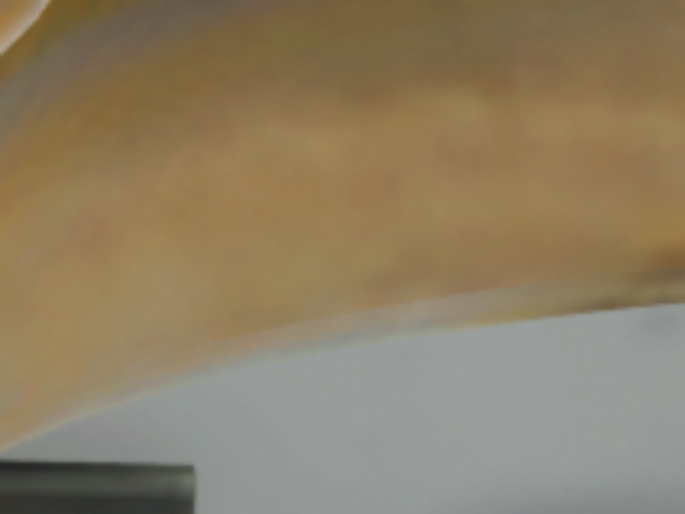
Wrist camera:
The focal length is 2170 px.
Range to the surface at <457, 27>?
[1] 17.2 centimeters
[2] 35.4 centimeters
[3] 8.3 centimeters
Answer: [3]
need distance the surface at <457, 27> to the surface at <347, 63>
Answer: 0.4 centimeters
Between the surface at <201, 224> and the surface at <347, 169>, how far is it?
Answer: 0.6 centimeters
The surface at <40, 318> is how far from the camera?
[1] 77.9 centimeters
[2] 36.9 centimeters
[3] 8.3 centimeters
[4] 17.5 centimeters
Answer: [3]
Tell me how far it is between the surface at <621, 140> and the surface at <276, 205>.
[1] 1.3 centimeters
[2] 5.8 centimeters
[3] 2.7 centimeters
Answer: [1]
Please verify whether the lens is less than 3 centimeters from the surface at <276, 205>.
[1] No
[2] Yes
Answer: [1]
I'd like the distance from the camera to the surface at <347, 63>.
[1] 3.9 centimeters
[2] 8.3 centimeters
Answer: [2]
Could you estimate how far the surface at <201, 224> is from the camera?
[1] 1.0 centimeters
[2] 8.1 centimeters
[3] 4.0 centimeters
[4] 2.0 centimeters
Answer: [2]
